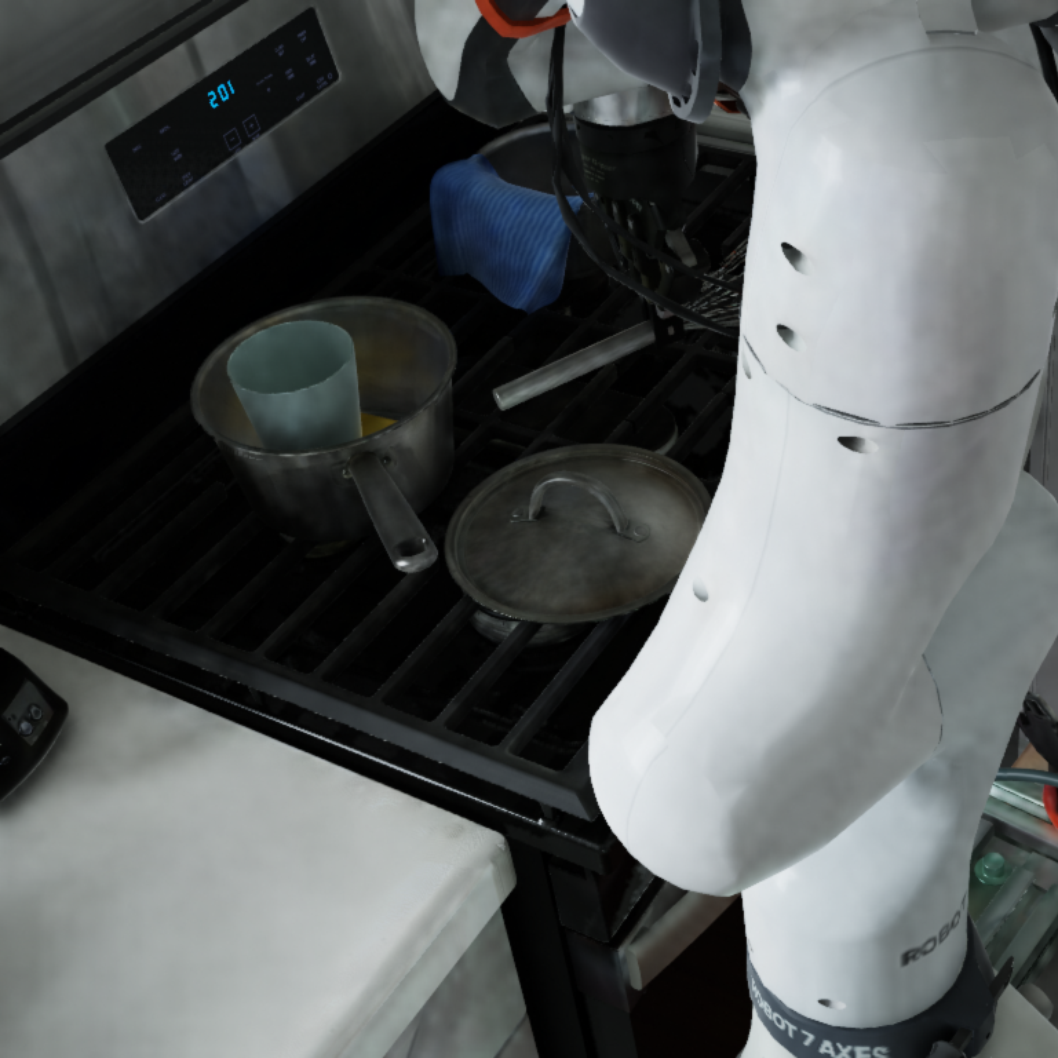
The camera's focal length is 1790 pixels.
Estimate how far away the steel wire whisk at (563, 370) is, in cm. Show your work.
Physical size: about 11.7 cm
Edge pixels: (496, 401), (652, 330)
Apparent size = sqrt((652 - 496)^2 + (401 - 330)^2) = 171 px
Distance = focal length * physical size / apparent size = 1790 * 11.7 / 171 = 122.5 cm
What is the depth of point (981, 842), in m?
1.140
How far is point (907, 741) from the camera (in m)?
0.730
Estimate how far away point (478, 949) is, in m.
1.154
